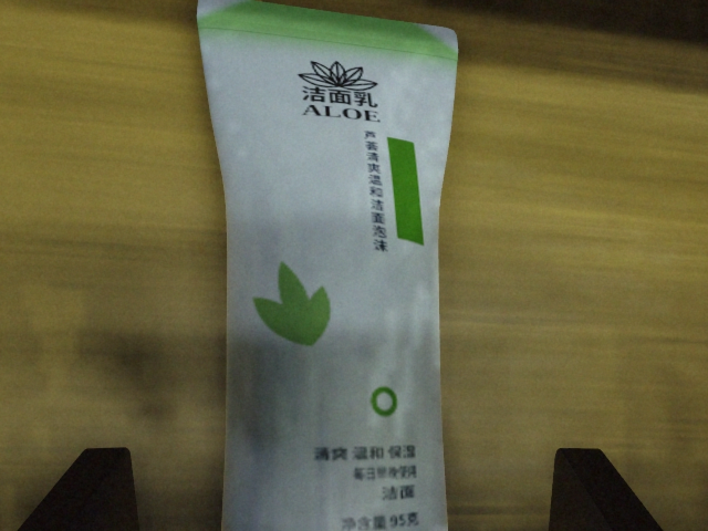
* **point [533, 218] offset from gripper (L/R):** Right by 5.0 centimetres
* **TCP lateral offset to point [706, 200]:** Right by 10.3 centimetres
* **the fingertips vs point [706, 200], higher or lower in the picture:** Lower
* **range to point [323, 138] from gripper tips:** 6.5 centimetres
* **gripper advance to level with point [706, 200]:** 6.6 centimetres
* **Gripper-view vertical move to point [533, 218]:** Up
